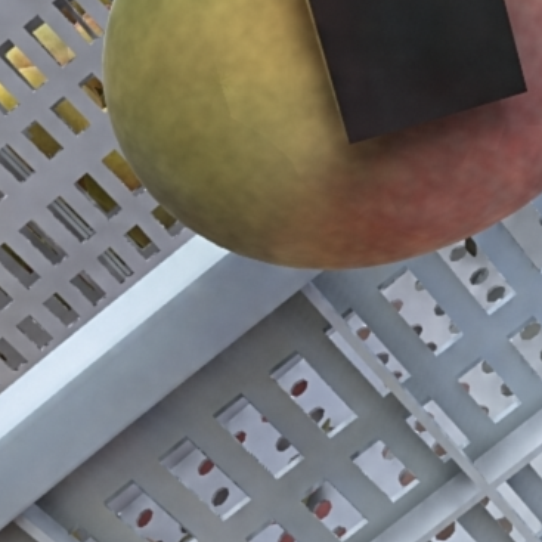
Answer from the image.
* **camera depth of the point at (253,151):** 12 cm
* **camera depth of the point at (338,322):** 31 cm
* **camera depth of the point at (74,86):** 61 cm
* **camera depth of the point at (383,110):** 11 cm
